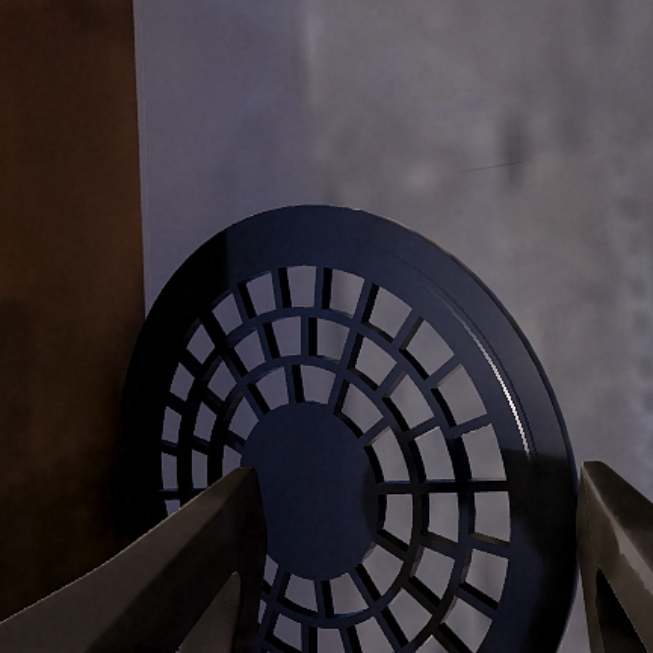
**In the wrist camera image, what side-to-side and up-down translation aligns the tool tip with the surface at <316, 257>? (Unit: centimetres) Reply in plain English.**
To face the surface at <316, 257> head-on, the hand should translate 1.8cm left and 2.1cm up.

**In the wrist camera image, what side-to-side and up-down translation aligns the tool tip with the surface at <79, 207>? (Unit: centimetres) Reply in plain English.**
To face the surface at <79, 207> head-on, the hand should translate 6.6cm left and 2.3cm up.

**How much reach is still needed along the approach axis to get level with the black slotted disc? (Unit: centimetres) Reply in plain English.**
Counting only the direction the gripper points, the black slotted disc is ahead of the jaw tips by 1.9cm.

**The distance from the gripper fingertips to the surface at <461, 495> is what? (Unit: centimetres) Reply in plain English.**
The distance separating the surface at <461, 495> from the fingertips is 1.1cm.

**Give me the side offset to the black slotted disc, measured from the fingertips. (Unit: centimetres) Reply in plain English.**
Measured left/right from the fingertips, the black slotted disc sits 1.8cm left.

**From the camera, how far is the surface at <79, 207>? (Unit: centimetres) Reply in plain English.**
Seen from the camera, the surface at <79, 207> lies at a depth of 15.4cm.

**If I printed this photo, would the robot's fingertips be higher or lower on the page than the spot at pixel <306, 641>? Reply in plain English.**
The robot's fingertips are higher in the photo.

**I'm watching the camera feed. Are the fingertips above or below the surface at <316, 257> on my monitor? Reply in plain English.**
The fingertips appear below the surface at <316, 257> in the camera image.

